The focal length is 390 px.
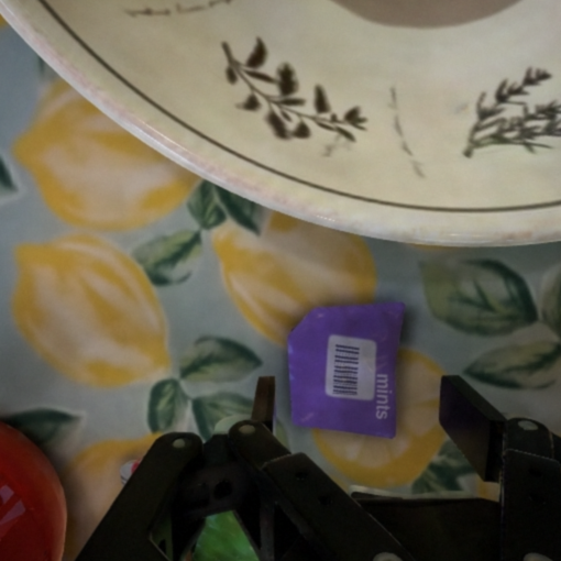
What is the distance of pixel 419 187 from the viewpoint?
123 millimetres

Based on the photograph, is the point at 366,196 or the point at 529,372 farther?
the point at 529,372

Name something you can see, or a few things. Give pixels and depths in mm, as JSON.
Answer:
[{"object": "small purple packet", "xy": [352, 398], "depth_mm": 187}]

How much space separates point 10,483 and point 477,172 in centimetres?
22.4

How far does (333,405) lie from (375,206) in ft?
0.37

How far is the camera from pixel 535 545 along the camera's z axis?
0.07 m

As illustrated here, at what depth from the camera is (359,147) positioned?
137mm

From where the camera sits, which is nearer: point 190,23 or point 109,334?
point 190,23

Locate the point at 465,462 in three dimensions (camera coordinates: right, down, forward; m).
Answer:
(0.096, 0.094, 0.201)

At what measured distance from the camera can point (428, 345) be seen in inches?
7.51

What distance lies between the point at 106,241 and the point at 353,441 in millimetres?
156

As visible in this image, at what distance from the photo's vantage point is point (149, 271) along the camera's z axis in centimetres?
18.4

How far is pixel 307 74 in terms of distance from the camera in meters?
0.15

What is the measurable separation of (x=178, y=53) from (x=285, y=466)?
13.1 cm

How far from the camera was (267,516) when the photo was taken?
9.2 cm

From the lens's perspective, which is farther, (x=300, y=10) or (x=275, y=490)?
(x=300, y=10)

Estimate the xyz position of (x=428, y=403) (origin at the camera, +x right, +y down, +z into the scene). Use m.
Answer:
(0.074, 0.062, 0.196)

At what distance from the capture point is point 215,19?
0.477 ft
